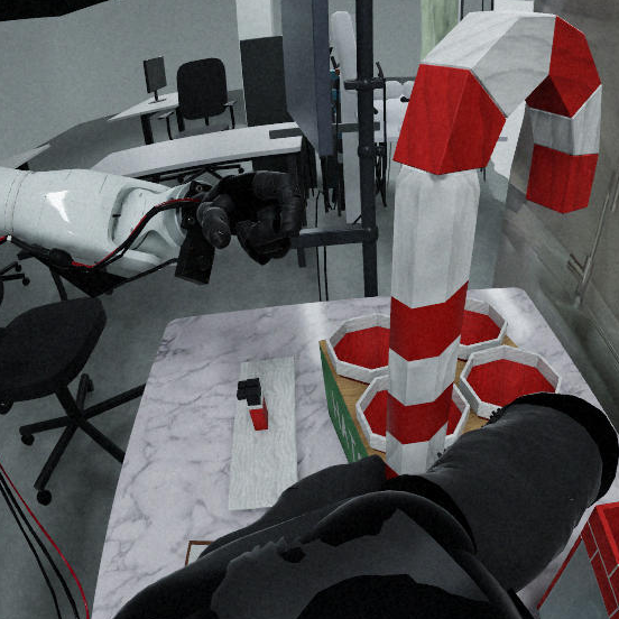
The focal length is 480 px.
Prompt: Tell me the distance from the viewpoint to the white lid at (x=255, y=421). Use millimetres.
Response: It's roughly 627 mm from the lens.

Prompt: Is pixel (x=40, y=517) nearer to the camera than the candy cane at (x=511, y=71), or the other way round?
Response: The closer one is the candy cane at (x=511, y=71).

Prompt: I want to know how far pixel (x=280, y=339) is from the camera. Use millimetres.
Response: Maybe 830 mm.

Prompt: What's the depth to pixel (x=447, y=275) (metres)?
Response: I'd estimate 0.080 m.

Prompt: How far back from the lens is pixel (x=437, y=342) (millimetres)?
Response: Somewhere near 88 mm.

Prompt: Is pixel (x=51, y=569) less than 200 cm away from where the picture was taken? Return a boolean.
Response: true

